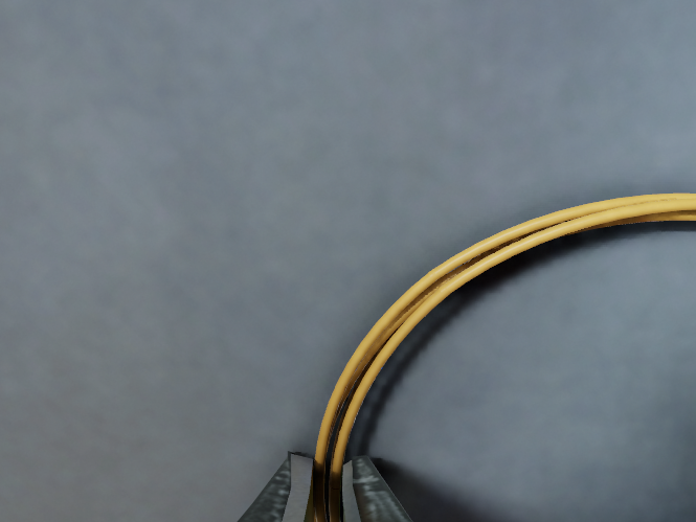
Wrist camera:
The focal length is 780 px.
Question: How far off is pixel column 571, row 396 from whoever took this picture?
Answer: The camera is separated from pixel column 571, row 396 by 14.0 cm.

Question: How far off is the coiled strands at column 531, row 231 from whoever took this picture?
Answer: The camera is separated from the coiled strands at column 531, row 231 by 11.9 cm.

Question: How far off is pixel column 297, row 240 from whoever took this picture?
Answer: The camera is separated from pixel column 297, row 240 by 12.5 cm.

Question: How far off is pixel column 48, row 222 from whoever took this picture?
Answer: The camera is separated from pixel column 48, row 222 by 12.4 cm.

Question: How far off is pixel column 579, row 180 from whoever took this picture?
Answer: The camera is separated from pixel column 579, row 180 by 12.1 cm.

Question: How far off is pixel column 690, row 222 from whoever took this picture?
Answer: The camera is separated from pixel column 690, row 222 by 12.5 cm.

